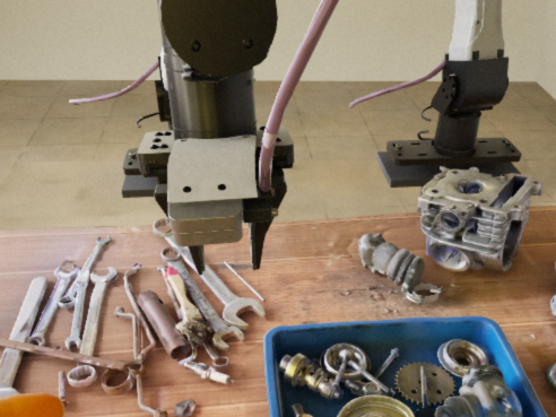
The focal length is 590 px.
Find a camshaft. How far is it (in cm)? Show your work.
Pixel: (302, 367)
Edges: (281, 360), (341, 396)
Size in the image = √((341 − 281)² + (396 − 360)²) = 70 px
Real size ≈ 6.6 cm
Depth = focal length × real size / size in the image = 590 × 6.6 / 70 = 55.6 cm
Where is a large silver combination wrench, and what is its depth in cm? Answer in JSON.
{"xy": [214, 284], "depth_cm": 68.0}
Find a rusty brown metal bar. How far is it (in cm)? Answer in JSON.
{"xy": [67, 355], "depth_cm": 58.0}
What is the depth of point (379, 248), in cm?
69.1
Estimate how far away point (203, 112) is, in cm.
37.1
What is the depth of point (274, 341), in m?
0.57
